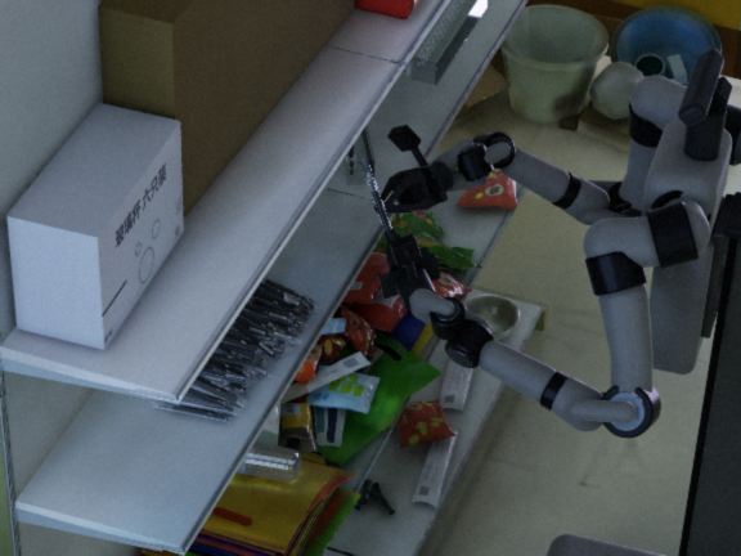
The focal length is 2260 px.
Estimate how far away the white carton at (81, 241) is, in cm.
326.6
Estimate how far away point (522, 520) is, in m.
4.849
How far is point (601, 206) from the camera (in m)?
4.006
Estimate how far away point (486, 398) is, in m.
4.968
